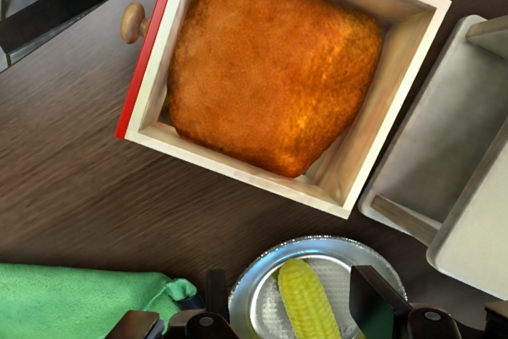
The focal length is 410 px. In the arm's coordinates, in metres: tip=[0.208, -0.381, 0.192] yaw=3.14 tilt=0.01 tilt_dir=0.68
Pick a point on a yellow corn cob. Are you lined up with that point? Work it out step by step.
Yellow corn cob: pixel (312, 325)
Going straight down, the gripper lands at: (250, 197)
Error right in the picture ≈ 0.041 m
Error up in the picture ≈ -0.087 m
Picture right, in the arm's axes = (cos(yaw), sin(yaw)) = (cos(3.14), sin(3.14)) = (-1.000, 0.002)
Picture up, in the arm's axes = (-sin(yaw), cos(yaw)) = (-0.002, -1.000)
Move = error right · picture right + error up · picture up = 0.041 · (-1.000, 0.002) + (-0.087) · (-0.002, -1.000) = (-0.041, 0.087) m
New position = tip + move = (0.208, -0.381) + (-0.041, 0.087) = (0.167, -0.294) m
Distance to move = √((-0.041)² + 0.087²) = 0.096 m
Lined up (within 0.02 m)? 0.096 ≥ 0.02, so no
